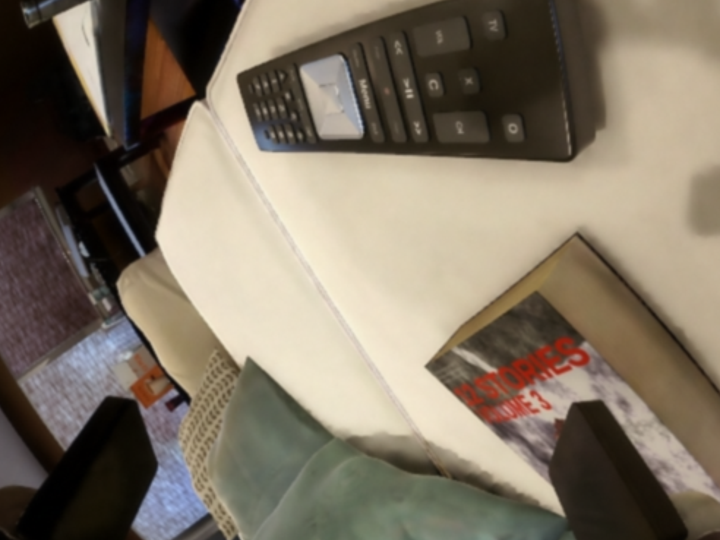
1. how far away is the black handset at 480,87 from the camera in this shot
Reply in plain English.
The distance between the lens and the black handset at 480,87 is 105 millimetres.
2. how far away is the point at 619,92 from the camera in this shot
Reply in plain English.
The distance between the lens and the point at 619,92 is 97 millimetres.
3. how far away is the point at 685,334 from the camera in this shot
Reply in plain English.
The distance between the lens and the point at 685,334 is 125 millimetres.
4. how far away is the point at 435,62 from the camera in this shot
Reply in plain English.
The distance between the lens and the point at 435,62 is 112 millimetres.
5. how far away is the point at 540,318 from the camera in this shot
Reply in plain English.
The distance between the lens and the point at 540,318 is 131 millimetres.
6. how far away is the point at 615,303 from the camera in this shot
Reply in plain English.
The distance between the lens and the point at 615,303 is 130 millimetres.
